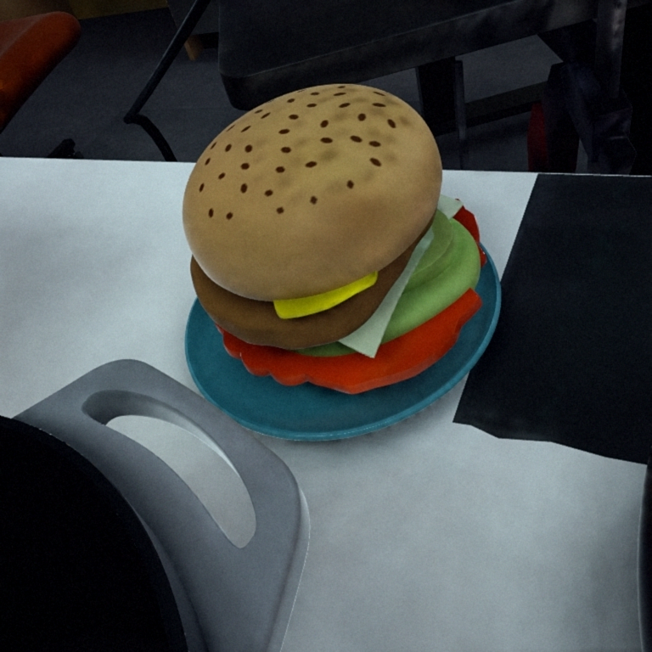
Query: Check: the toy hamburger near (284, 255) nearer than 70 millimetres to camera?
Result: no
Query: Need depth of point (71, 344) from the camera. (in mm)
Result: roughly 227 millimetres
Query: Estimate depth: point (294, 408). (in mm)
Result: roughly 182 millimetres
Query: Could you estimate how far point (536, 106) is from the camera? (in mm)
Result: roughly 434 millimetres
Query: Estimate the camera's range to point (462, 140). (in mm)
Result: roughly 391 millimetres
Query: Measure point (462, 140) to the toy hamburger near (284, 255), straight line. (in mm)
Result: roughly 282 millimetres
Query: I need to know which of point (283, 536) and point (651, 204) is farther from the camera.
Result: point (651, 204)
